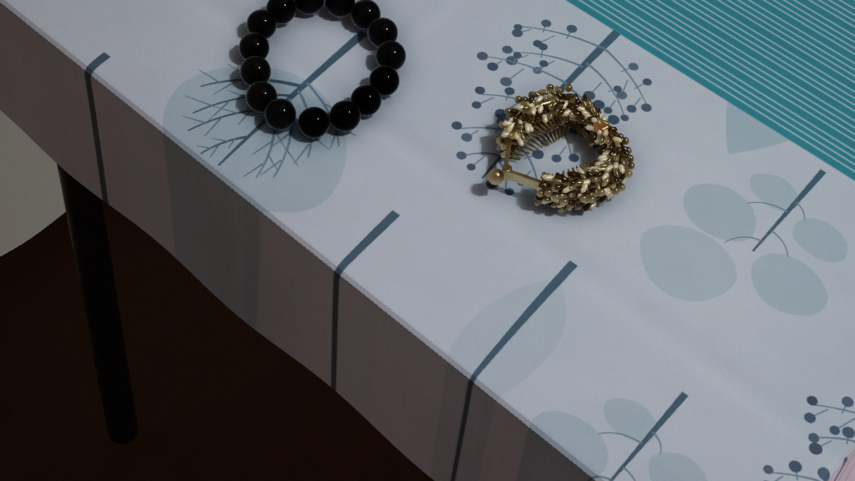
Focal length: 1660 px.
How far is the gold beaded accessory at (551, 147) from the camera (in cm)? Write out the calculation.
Real size ≈ 6.7 cm
Edge pixels: (501, 131), (632, 173)
Size in pixels = √((632 − 501)² + (173 − 131)²) = 138 px
Depth = focal length × real size ÷ size in pixels = 1660 × 6.7 ÷ 138 = 80.6 cm
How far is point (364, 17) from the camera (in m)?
0.85
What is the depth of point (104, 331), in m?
1.37
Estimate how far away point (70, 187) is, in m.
1.21
